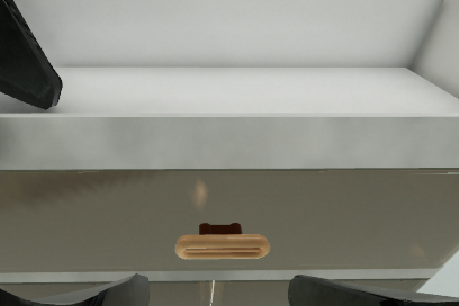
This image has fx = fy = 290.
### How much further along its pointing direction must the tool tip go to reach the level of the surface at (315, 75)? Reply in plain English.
The approach-axis offset between the TCP and the surface at (315, 75) is 7.5 cm.

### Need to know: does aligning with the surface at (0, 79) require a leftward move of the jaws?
Yes.

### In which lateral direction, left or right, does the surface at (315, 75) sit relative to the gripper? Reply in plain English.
In this image, the surface at (315, 75) sits on the gripper's right.

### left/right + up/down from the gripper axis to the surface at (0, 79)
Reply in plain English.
To center the surface at (0, 79) on the tool axis, the gripper moves 7.8 cm left and 7.0 cm up.

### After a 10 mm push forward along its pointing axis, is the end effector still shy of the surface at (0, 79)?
Yes.

